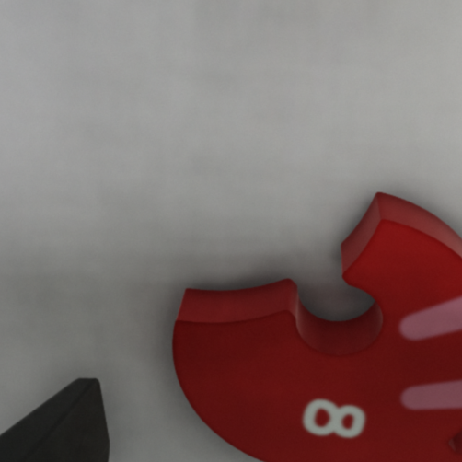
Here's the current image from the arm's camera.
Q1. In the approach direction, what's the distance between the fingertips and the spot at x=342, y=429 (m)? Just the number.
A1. 0.006

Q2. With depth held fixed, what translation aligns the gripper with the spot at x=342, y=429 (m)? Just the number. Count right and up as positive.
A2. 0.001, -0.010

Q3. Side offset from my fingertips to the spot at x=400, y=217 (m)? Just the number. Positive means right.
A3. 0.008

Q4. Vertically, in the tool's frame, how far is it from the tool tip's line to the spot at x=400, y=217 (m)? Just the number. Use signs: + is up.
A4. 0.027

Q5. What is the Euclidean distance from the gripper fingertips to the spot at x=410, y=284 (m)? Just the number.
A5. 0.021

